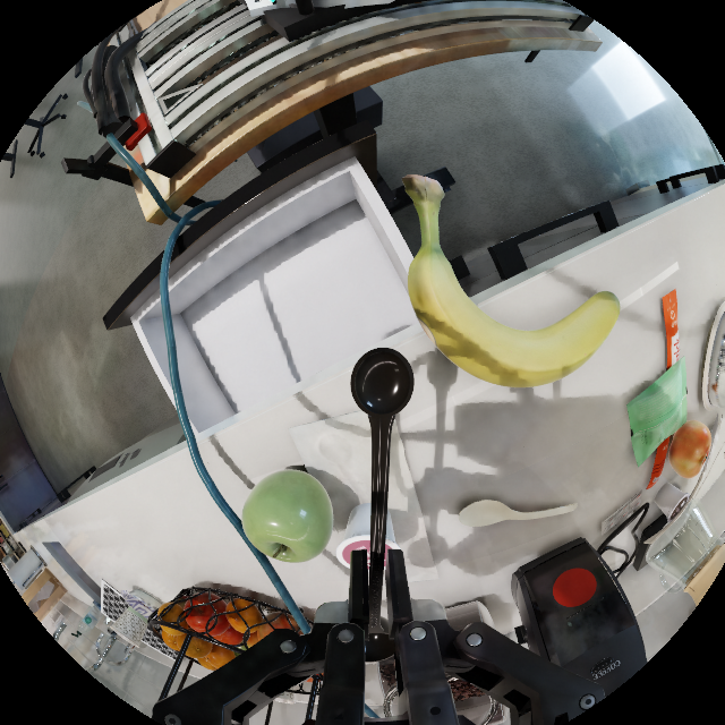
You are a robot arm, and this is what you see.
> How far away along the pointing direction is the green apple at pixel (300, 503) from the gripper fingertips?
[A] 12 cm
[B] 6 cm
B
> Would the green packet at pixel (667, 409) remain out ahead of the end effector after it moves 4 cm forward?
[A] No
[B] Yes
B
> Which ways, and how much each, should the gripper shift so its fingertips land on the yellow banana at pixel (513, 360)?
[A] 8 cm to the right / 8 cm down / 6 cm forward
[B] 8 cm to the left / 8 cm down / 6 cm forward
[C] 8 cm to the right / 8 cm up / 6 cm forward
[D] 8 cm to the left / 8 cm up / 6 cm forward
C
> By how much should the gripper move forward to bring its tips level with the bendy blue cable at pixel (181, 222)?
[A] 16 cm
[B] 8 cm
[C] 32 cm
A
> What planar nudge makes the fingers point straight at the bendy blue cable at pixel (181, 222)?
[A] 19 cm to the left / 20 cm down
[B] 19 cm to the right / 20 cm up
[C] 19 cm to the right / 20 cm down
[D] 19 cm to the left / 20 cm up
D
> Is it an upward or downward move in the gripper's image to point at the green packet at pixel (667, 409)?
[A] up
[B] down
A
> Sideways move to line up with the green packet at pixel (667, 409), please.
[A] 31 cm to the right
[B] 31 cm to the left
A
